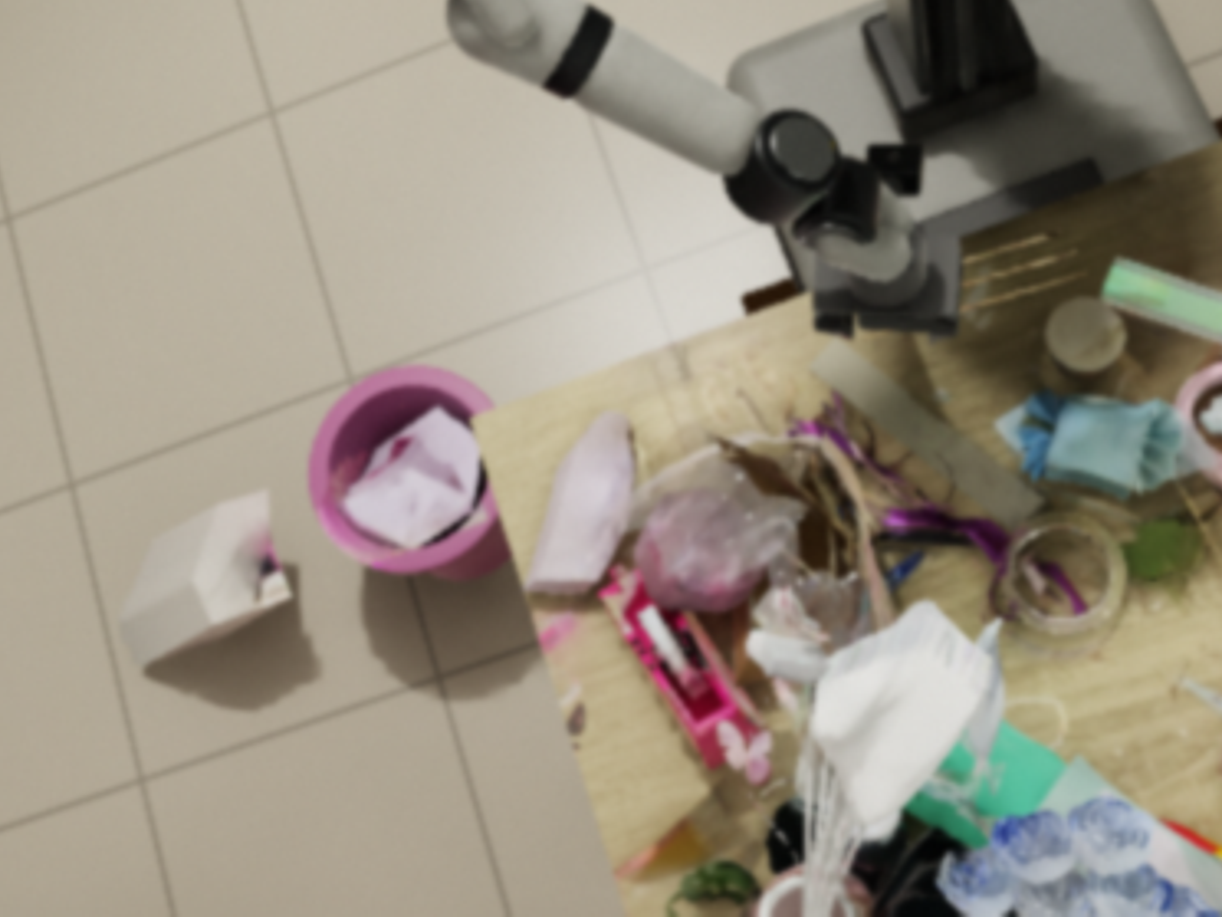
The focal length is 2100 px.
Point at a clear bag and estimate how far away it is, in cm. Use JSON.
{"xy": [711, 566], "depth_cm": 165.7}
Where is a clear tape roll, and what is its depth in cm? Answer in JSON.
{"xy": [1111, 553], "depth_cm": 165.0}
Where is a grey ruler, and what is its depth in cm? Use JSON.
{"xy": [1003, 491], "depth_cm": 169.8}
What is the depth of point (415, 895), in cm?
248.5
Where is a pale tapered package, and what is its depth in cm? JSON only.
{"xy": [599, 468], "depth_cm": 176.3}
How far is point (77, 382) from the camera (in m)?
2.810
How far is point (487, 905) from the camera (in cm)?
245.7
